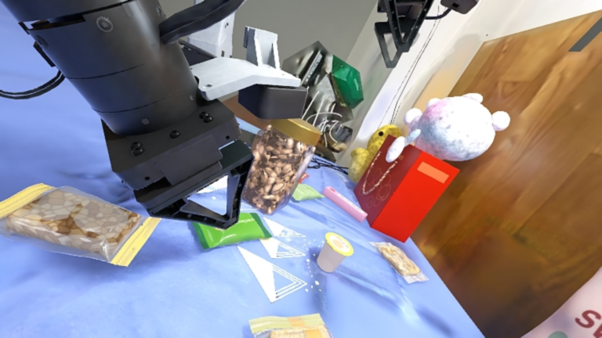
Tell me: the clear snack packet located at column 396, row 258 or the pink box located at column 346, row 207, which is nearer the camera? The clear snack packet.
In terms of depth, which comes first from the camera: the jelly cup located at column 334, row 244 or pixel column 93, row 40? Pixel column 93, row 40.
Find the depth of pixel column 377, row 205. 50.6cm.
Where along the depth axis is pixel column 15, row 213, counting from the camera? 16.4cm.
